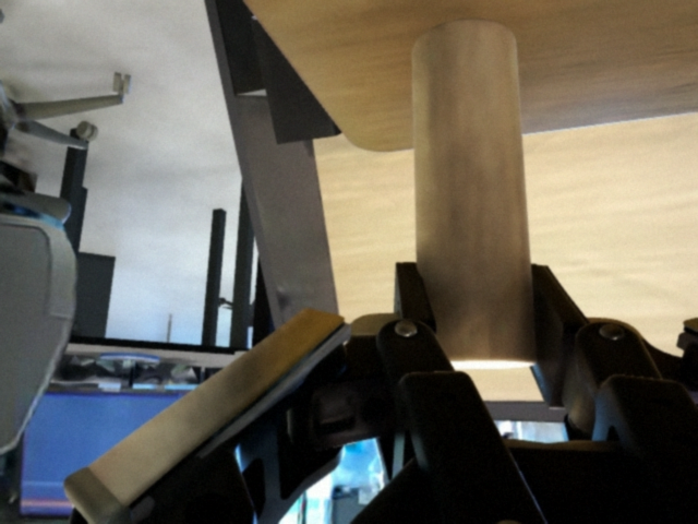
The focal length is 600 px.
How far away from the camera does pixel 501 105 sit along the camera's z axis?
0.155 m

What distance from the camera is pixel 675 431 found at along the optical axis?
8.6cm

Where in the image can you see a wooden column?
(466, 99)

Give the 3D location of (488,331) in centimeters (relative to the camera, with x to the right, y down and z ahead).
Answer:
(3.2, 1.6, 14.0)

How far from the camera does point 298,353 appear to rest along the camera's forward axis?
10.6 centimetres

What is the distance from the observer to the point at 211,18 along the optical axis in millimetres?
308

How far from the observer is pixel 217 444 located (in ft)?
0.288

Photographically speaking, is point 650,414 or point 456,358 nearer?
point 650,414

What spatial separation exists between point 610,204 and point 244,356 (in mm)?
238

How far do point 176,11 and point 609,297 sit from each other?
4.695ft

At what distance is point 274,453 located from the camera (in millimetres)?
102

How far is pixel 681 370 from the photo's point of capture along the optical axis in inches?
4.65

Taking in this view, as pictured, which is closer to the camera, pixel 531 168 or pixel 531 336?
pixel 531 336

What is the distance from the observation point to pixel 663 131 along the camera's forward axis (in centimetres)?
27.1

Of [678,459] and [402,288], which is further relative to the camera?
[402,288]

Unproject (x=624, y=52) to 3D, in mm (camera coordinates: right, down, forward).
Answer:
(98, -75, 216)

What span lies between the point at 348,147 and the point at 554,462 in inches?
9.57

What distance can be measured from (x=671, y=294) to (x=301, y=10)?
0.225 metres
